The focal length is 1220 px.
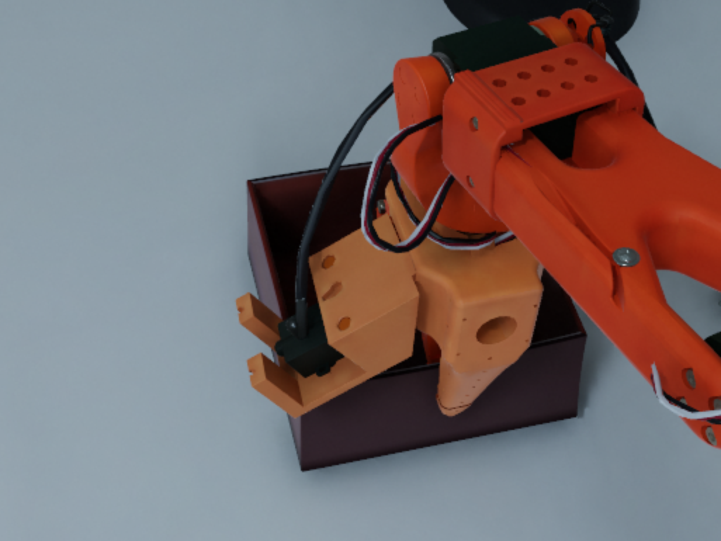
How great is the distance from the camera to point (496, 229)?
0.405 m

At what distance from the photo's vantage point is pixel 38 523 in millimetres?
486

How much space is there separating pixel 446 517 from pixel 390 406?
5.4cm

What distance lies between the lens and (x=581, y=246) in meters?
0.305

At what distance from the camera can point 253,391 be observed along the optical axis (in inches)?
20.83

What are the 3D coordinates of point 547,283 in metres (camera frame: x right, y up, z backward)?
(0.080, -0.005, -0.516)

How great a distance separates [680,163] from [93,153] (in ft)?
1.179

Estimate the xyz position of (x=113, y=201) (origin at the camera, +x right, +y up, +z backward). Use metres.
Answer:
(-0.119, 0.033, -0.591)

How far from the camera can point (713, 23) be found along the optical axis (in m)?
0.704

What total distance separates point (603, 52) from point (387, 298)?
0.107 m

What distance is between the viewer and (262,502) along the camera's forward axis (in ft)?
1.629

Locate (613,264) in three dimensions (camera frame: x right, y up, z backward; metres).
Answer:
(0.063, 0.001, -0.302)

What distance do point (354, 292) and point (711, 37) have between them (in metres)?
0.376

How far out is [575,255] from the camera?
1.009ft

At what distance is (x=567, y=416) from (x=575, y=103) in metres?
0.216

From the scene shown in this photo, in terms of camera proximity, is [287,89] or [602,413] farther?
[287,89]

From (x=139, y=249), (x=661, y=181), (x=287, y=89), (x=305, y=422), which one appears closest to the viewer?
(x=661, y=181)

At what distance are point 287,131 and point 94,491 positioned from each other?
8.59 inches

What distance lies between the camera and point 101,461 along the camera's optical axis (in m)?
0.504

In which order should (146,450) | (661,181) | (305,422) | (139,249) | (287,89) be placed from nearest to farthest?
(661,181), (305,422), (146,450), (139,249), (287,89)

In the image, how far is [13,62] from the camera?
64.7 cm

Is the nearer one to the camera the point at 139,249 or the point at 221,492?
the point at 221,492

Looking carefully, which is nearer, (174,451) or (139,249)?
(174,451)
